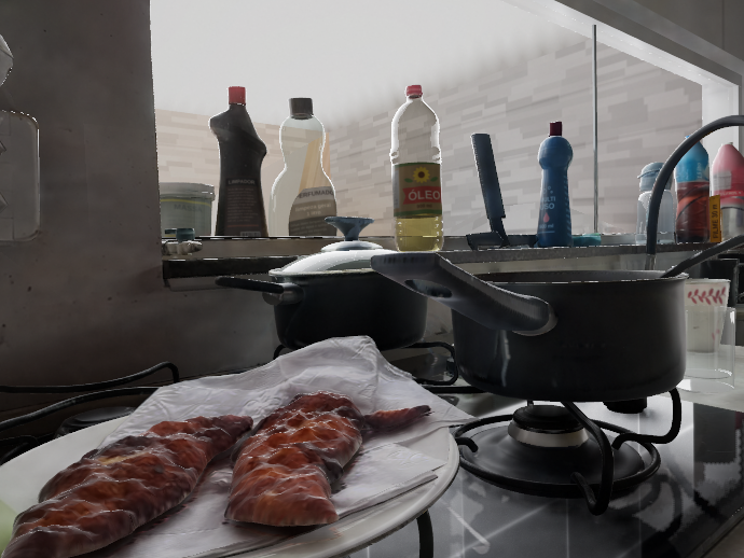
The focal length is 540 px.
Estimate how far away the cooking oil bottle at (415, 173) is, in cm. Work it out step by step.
Physical span ≈ 7.6 cm
Opposite edges: (391, 174), (440, 172)
Apparent span = √((440 − 391)² + (174 − 172)²) = 49 px
Distance from the camera = focal length × physical span / apparent span = 540 × 7.6 / 49 = 83.8 cm
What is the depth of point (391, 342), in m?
0.520
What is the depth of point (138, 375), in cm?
46.0
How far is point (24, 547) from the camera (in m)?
0.136
